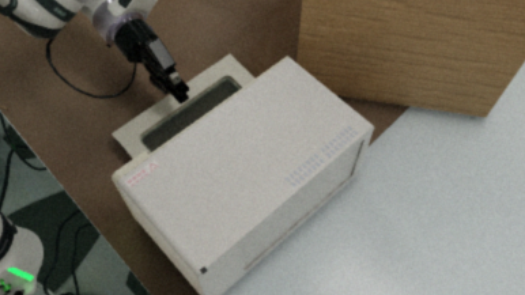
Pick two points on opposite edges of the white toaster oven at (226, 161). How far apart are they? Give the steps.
Real span ≈ 37.7 cm
Endpoints: (146, 231), (318, 81)
Apparent span = √((318 - 146)² + (231 - 81)²) = 228 px
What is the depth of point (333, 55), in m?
0.951
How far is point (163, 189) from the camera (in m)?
0.748
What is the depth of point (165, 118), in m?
0.996
